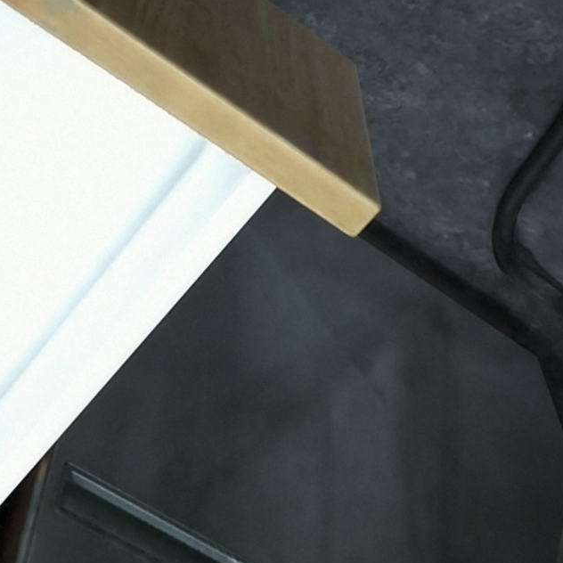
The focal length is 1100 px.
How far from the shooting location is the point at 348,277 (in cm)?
118.9

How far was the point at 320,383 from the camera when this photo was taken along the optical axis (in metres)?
0.987

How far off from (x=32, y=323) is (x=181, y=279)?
6.37 inches

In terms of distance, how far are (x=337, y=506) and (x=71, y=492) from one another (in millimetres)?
242

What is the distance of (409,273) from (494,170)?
186 mm

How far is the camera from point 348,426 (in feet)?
3.172

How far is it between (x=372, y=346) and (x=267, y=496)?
32.2 cm

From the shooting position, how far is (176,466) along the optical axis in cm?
77.3

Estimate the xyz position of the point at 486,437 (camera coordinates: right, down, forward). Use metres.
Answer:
(0.207, 0.157, 1.131)

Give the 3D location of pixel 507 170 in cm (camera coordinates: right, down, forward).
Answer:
(28.2, -13.9, 137.7)

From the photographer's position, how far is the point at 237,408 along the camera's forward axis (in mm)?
873

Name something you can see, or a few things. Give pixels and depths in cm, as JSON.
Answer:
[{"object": "chair", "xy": [518, 272], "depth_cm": 130.2}]

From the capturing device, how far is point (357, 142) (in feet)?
1.565

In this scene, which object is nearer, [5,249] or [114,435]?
[5,249]

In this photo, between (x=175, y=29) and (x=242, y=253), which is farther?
(x=242, y=253)

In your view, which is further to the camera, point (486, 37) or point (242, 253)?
point (486, 37)

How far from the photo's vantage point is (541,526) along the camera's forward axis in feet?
3.511

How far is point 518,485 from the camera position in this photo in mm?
1101
